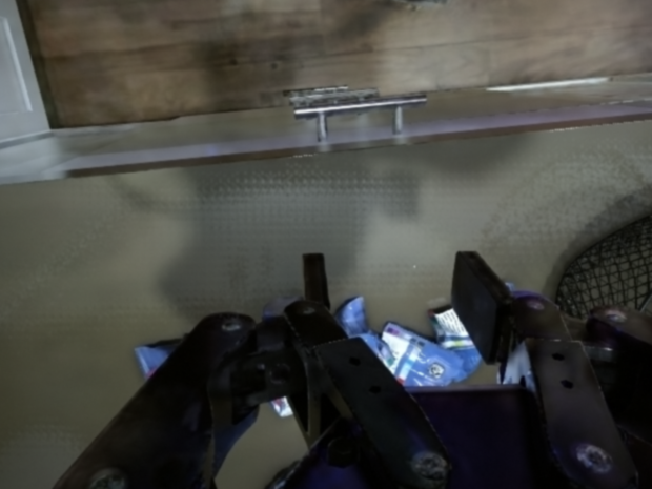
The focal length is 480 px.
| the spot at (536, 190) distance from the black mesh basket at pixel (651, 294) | 0.116 meters |
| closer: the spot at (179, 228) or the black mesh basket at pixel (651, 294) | the black mesh basket at pixel (651, 294) |
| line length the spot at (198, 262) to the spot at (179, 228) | 0.029 meters |
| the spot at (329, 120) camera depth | 0.654 meters |
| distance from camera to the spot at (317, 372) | 0.099 meters |
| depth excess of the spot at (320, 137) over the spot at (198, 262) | 0.096 meters |
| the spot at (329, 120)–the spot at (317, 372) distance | 0.588 meters |
